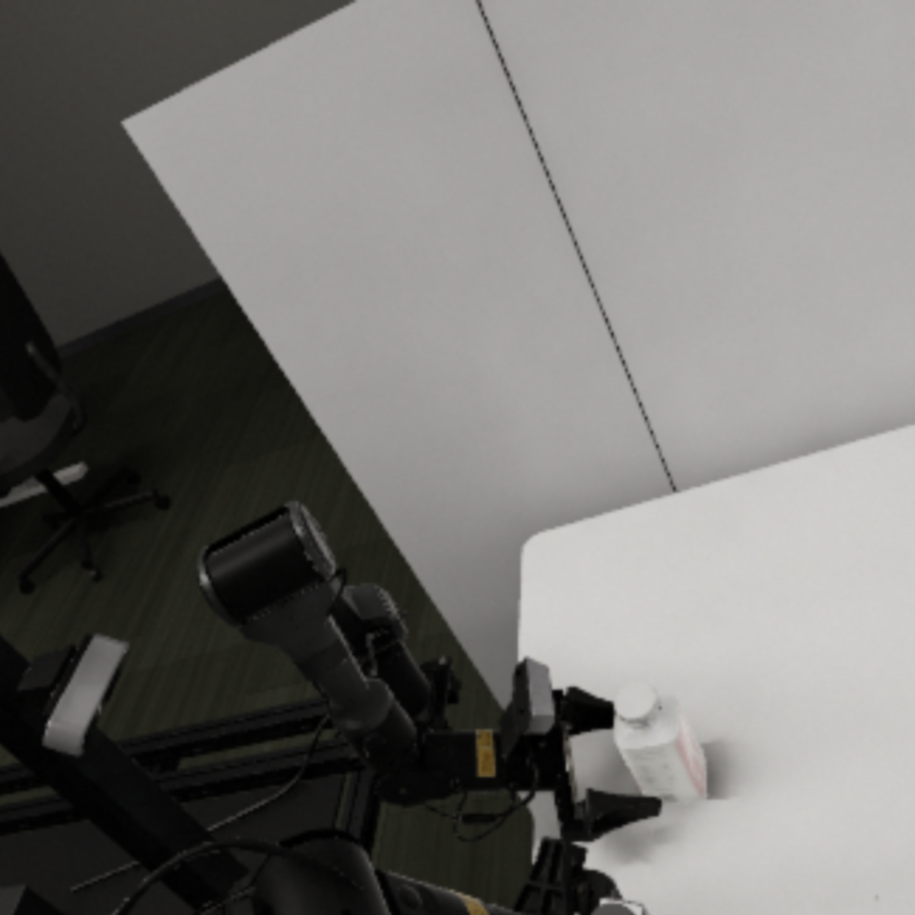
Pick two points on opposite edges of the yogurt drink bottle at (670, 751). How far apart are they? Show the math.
Actual size: about 7.0 cm
Endpoints: (630, 772), (695, 739)
Size in the image = sqrt((695 - 630)^2 + (772 - 739)^2) = 73 px
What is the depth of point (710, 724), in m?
0.945
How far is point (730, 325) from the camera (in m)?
1.084
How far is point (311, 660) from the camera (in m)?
0.783
